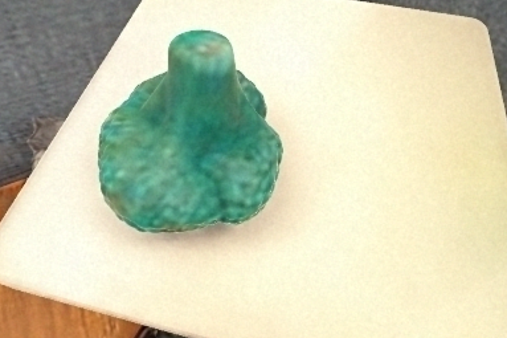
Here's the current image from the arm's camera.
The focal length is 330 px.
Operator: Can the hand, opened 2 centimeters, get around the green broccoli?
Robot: No
